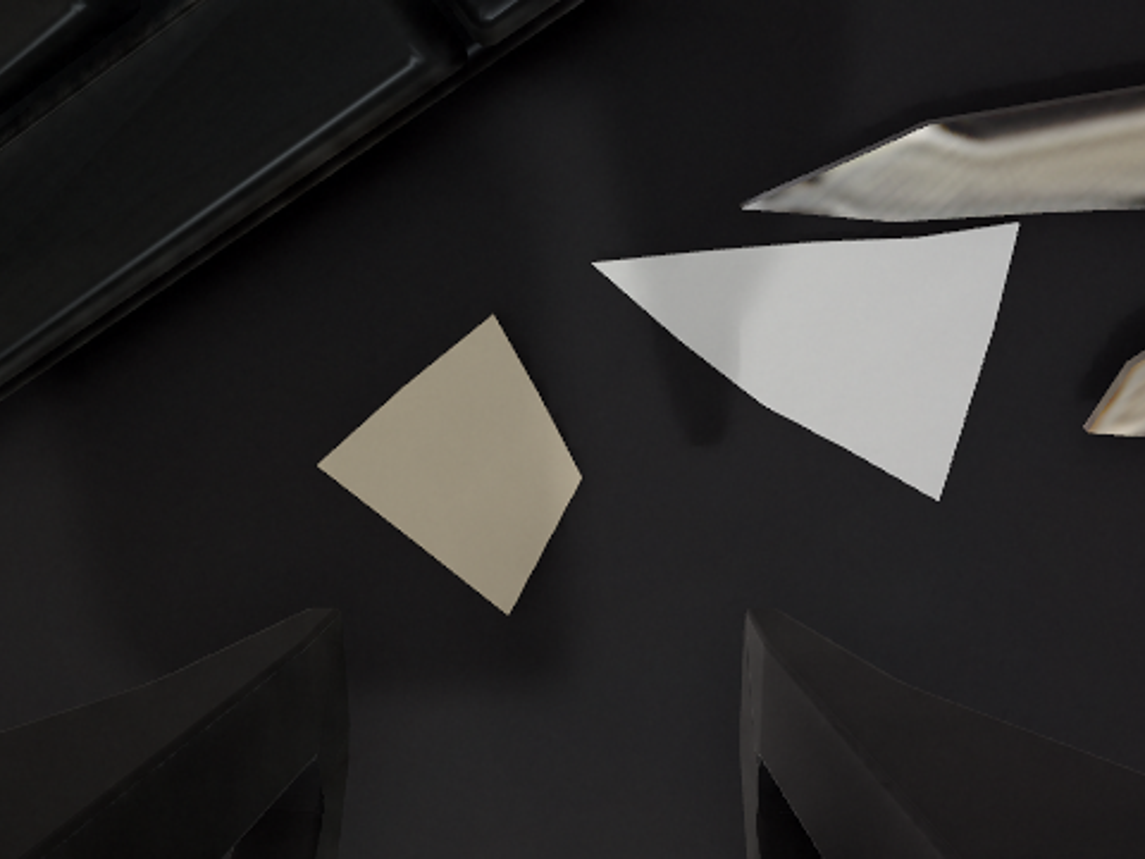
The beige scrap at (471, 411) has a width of 0.020 m.
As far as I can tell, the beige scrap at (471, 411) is 0.162 m from the camera.
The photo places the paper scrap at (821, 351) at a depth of 0.160 m.
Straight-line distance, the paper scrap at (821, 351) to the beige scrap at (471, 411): 0.033 m.
